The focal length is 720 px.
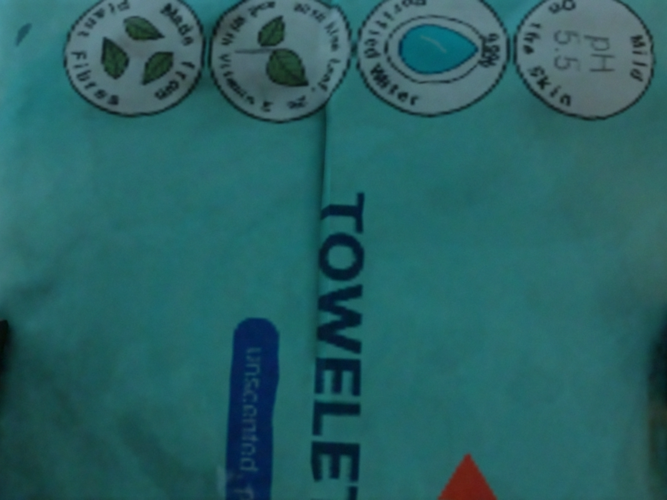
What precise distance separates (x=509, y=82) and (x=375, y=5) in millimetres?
16

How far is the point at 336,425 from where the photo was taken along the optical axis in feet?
0.219

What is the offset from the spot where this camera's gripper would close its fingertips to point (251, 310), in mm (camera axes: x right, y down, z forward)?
(-8, -12, -24)

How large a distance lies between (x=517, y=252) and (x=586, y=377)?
0.044ft

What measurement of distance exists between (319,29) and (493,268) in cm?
3.0

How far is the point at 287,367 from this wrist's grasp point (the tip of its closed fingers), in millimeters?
26

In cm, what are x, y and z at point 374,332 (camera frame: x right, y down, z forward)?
(0.4, 0.8, 6.8)

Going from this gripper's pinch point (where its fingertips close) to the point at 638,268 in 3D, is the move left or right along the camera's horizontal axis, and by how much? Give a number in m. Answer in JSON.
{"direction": "right", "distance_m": 0.030}

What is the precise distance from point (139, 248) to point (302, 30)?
1.09 inches

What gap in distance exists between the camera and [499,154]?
0.228 feet

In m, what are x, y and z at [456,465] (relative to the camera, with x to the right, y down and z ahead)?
(0.011, 0.020, 0.065)

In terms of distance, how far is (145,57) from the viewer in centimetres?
7.5

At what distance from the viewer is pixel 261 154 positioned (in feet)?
0.243

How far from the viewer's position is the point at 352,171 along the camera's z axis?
0.232 feet

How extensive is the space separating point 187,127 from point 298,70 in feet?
0.042

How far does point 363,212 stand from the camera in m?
0.070

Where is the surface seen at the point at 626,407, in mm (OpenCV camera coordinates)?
(28, 15, 67)

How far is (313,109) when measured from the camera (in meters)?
0.074

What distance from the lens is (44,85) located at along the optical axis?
75 mm

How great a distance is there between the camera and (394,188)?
70 millimetres
